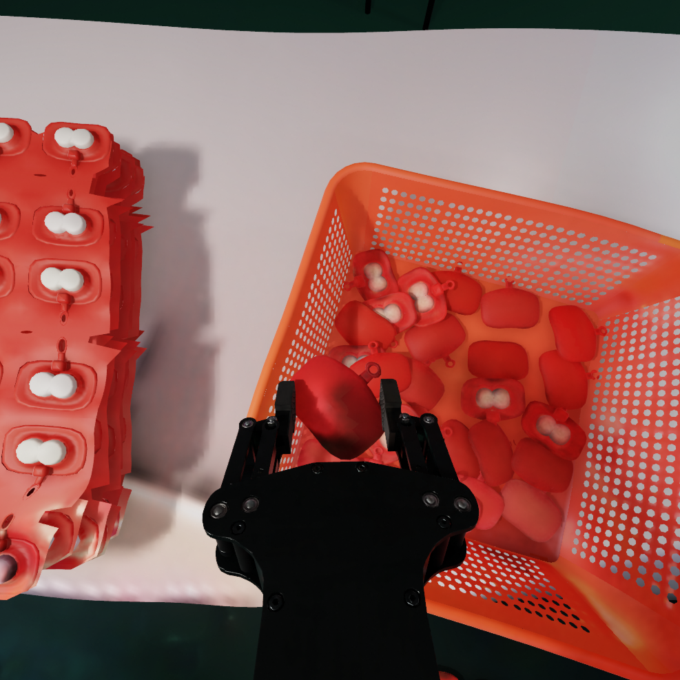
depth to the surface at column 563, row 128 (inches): 14.5
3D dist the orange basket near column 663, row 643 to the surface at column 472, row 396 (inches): 7.1
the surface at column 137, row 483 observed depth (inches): 12.1
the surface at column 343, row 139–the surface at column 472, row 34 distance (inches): 7.5
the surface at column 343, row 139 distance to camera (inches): 14.4
